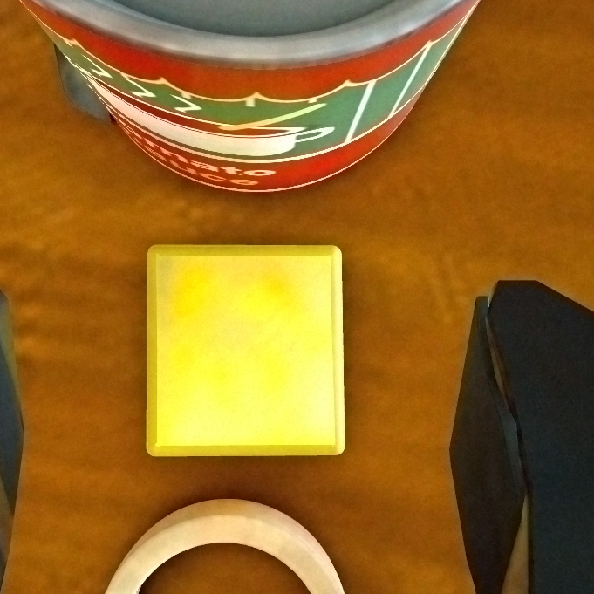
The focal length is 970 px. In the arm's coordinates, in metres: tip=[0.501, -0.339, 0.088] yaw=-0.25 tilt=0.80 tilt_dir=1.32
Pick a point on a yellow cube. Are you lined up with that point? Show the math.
Yellow cube: pixel (211, 324)
Spot straight below the gripper: (245, 345)
Offset right in the picture ≈ -0.005 m
Offset up in the picture ≈ 0.003 m
Picture right, in the arm's axes = (cos(yaw), sin(yaw)) = (cos(-0.25), sin(-0.25)) = (0.969, -0.247)
Picture up, in the arm's axes = (-sin(yaw), cos(yaw)) = (0.247, 0.969)
Move = offset right * picture right + offset up * picture up = -0.005 * (0.969, -0.247) + 0.003 * (0.247, 0.969) = (-0.004, 0.004) m
Goal = tip + move = (0.501, -0.339) + (-0.004, 0.004) = (0.497, -0.335) m
Distance to move = sqrt((-0.004)^2 + 0.004^2) = 0.006 m
Lined up (within 0.02 m)? 0.006 < 0.02, so yes
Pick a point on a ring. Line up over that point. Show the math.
Ring: pixel (135, 565)
Spot straight below the gripper: (245, 345)
Offset right in the picture ≈ -0.018 m
Offset up in the picture ≈ -0.035 m
Picture right, in the arm's axes = (cos(yaw), sin(yaw)) = (cos(-0.25), sin(-0.25)) = (0.969, -0.247)
Picture up, in the arm's axes = (-sin(yaw), cos(yaw)) = (0.247, 0.969)
Move = offset right * picture right + offset up * picture up = -0.018 * (0.969, -0.247) + (-0.035) * (0.247, 0.969) = (-0.026, -0.029) m
Goal = tip + move = (0.501, -0.339) + (-0.026, -0.029) = (0.475, -0.368) m
Distance to move = sqrt((-0.026)^2 + (-0.029)^2) = 0.039 m
Lined up before moving (within 0.02 m)? 0.039 >= 0.02, so no
